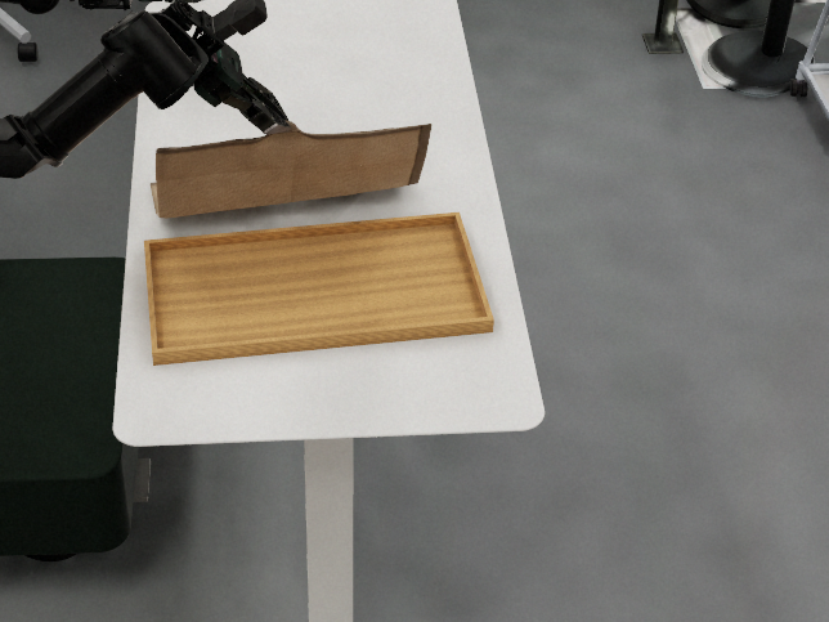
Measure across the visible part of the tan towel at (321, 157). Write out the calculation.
True size ≈ 42.0 cm
Endpoints: (156, 179), (428, 144)
Size in pixels = √((428 − 156)² + (179 − 144)²) = 274 px
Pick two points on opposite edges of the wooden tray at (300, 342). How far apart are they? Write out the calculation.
True size ≈ 50.1 cm
Endpoints: (151, 357), (494, 324)
Size in pixels = √((494 − 151)² + (357 − 324)²) = 345 px
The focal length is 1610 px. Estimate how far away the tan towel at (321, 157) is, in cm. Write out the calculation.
Distance from the camera = focal length × true size / size in pixels = 1610 × 42.0 / 274 = 246.8 cm
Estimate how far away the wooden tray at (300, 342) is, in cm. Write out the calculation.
Distance from the camera = focal length × true size / size in pixels = 1610 × 50.1 / 345 = 233.8 cm
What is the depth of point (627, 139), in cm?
415.7
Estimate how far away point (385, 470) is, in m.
3.241
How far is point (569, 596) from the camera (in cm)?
299.5
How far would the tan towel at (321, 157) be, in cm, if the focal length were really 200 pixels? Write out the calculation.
Distance from the camera = focal length × true size / size in pixels = 200 × 42.0 / 274 = 30.7 cm
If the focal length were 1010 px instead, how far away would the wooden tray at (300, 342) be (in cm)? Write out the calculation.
Distance from the camera = focal length × true size / size in pixels = 1010 × 50.1 / 345 = 146.7 cm
